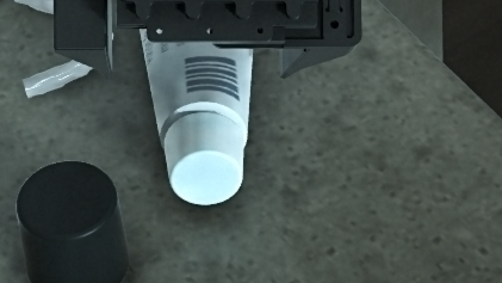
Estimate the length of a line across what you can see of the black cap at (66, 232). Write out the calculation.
Physical size ≈ 4.2 cm
Endpoints: (21, 242), (122, 222)
Size in pixels = sqrt((122 - 21)^2 + (242 - 222)^2) = 103 px
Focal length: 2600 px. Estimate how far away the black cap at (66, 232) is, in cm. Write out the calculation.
Distance = focal length * physical size / size in pixels = 2600 * 4.2 / 103 = 106.0 cm
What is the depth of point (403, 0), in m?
1.54
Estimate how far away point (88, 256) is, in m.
1.05
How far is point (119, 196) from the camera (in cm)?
110.7
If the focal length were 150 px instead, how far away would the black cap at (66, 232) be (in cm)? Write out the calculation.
Distance = focal length * physical size / size in pixels = 150 * 4.2 / 103 = 6.1 cm
